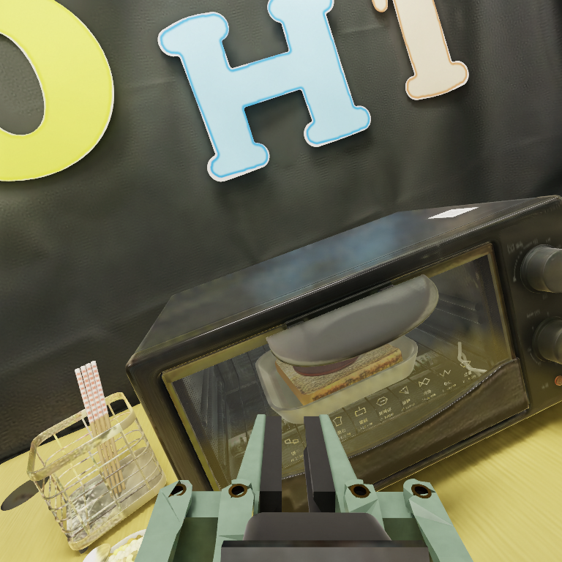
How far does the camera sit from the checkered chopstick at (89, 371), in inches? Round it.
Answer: 17 inches
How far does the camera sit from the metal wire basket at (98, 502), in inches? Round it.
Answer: 15 inches
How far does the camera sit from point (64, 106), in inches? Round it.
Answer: 21 inches
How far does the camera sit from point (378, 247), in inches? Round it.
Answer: 12 inches
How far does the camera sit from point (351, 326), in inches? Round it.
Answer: 8 inches
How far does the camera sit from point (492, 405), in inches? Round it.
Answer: 11 inches
